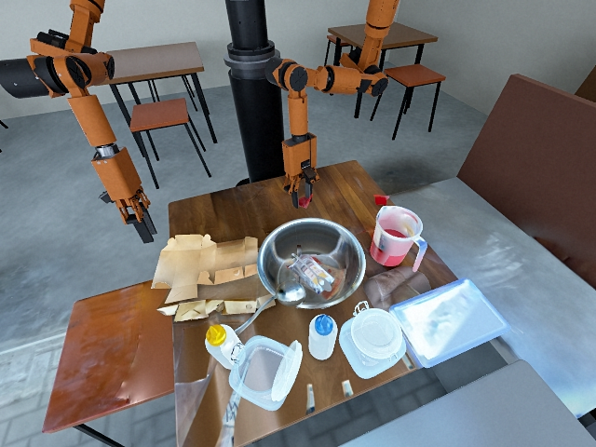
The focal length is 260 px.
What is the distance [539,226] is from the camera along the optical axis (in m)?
0.991

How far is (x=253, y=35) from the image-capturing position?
687 millimetres

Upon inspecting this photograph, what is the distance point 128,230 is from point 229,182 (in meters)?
0.732

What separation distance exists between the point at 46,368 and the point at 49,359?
34 mm

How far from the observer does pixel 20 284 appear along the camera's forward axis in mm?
1423

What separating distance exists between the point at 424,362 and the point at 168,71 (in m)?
2.204

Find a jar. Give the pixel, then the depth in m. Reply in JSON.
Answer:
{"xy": [270, 370], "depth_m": 0.553}

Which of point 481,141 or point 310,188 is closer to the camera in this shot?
point 310,188

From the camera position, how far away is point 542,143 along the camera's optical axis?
35.92 inches

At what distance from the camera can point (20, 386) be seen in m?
1.096

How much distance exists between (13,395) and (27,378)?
0.063m

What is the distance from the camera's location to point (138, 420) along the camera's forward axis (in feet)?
3.311

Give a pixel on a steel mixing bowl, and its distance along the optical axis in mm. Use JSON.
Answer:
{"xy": [329, 234], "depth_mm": 713}

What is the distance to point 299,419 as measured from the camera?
0.497m

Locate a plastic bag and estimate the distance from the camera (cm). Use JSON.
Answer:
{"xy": [339, 274], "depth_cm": 69.4}

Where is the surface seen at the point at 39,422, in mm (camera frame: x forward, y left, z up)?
(1012, 1005, -773)

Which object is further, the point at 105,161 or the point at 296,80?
the point at 296,80

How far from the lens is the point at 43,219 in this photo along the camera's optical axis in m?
1.754

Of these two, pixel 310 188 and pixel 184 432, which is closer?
pixel 184 432

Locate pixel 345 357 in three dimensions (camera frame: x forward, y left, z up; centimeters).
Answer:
(56.8, -10.3, -29.2)
